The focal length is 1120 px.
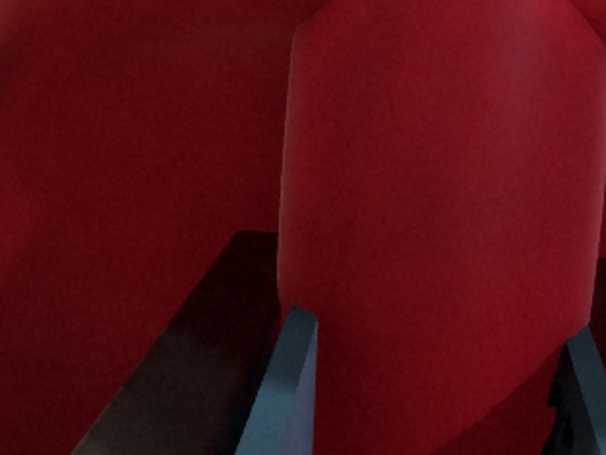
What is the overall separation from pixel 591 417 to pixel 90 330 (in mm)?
58

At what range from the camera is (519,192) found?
0.068 metres

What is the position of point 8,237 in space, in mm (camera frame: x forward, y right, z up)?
(100, -25, -1)

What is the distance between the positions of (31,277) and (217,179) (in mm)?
20

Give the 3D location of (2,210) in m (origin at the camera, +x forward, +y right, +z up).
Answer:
(0.099, -0.025, 0.001)

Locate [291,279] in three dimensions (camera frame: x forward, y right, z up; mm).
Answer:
(76, -1, -4)

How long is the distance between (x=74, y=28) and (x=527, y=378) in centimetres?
4.1

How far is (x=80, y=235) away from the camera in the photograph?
3.96 inches

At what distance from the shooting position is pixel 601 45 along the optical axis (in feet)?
0.237

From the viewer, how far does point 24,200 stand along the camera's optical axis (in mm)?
98

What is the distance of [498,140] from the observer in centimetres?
6.8

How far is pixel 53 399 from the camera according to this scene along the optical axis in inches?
4.39

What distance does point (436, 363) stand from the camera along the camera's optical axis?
0.070 metres

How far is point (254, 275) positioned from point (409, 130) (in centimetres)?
1.9

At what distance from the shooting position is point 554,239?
7.0 cm

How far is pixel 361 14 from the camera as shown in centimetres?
7.0

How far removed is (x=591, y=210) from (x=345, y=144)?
0.017 metres

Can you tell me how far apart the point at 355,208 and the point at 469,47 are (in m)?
0.012
